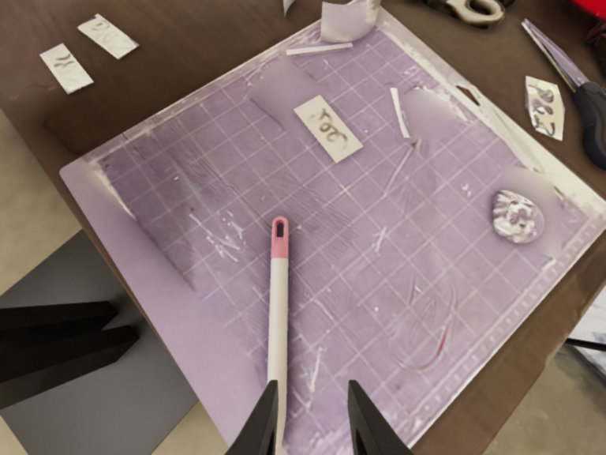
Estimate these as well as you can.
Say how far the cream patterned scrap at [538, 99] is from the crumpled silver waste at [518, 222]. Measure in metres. 0.144 m
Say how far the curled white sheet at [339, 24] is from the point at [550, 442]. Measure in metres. 1.405 m
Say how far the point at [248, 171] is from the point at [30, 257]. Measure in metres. 1.278 m
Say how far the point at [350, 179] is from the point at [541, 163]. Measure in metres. 0.176 m
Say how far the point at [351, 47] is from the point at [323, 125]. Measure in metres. 0.098 m
